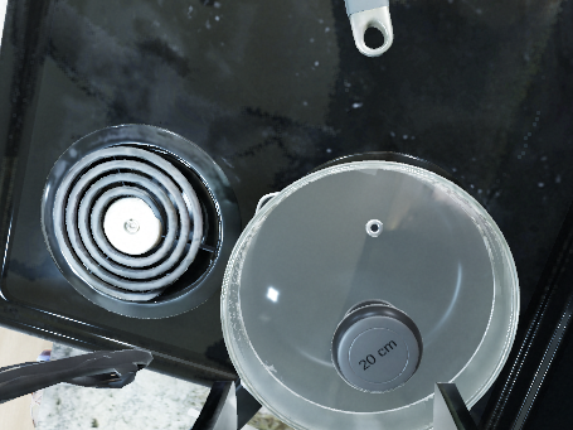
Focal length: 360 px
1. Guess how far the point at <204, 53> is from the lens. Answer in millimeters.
336 millimeters.
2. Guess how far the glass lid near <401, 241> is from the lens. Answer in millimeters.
216 millimeters.
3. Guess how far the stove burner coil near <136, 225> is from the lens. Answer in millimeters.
357 millimeters.
